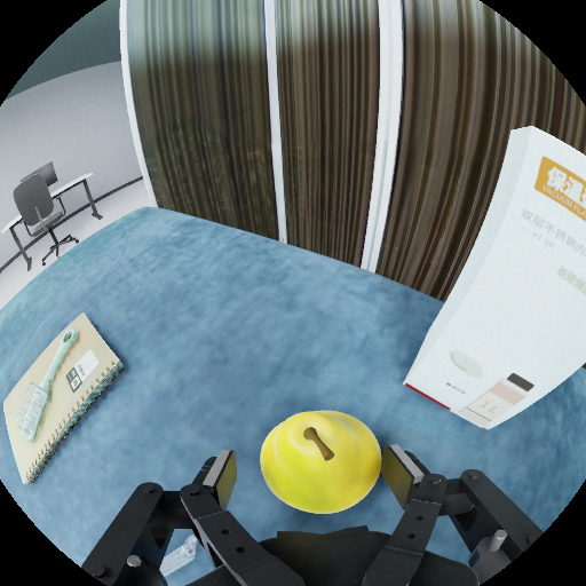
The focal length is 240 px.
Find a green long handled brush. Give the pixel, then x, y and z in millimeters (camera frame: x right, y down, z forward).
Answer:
[42,394], at (-288, 117, 147)

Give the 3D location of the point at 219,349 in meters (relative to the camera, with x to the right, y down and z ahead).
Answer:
(-0.074, 0.056, 0.226)

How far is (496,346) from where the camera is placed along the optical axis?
0.353ft

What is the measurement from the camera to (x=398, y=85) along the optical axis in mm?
339

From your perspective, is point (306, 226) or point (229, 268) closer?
point (229, 268)

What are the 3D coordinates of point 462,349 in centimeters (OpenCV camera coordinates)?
(11.3, 3.8, 12.8)

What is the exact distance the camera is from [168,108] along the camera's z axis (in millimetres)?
510

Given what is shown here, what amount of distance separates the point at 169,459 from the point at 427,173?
643mm

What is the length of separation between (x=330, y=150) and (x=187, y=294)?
1.977 ft

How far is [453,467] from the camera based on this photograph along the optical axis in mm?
126

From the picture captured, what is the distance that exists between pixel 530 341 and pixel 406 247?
0.541 metres

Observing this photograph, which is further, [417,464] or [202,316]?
[202,316]

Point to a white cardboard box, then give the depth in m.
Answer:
(538, 318), 0.080 m

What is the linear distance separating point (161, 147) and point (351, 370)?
79.9 cm

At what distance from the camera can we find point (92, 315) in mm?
263

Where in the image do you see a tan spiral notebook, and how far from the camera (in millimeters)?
[84, 369], 185 millimeters

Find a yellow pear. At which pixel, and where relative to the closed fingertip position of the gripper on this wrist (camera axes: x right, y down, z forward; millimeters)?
(306, 474), offset (-4, -15, -29)

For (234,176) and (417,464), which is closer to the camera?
(417,464)

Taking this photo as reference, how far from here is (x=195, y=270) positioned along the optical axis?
0.323 meters

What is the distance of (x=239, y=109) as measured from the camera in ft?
2.150

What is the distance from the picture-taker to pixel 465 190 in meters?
0.396
